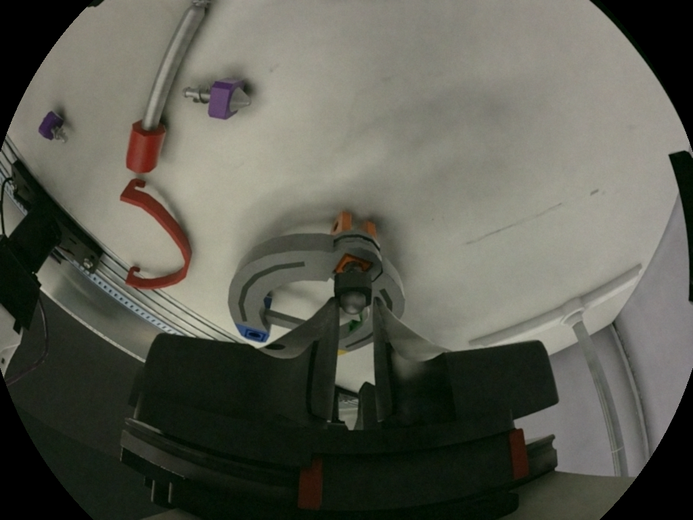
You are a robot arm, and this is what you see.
**Question:** Now determine: the band located at [133, 194] or the stud located at [232, 89], which is farther from the camera?
**Answer:** The band is further away.

**Question:** Can you tell how much farther the camera is from pixel [502, 252] than from pixel [334, 21]? A rough figure will do.
**Answer:** The gap is 12 cm.

**Question:** How far is the band located at [133, 194] from the stud located at [232, 89]? A rough figure will do.
**Answer:** They're about 12 cm apart.

**Question:** Is pixel [464, 313] in front of pixel [327, 85], as seen from the camera? Answer yes or no.
**Answer:** no

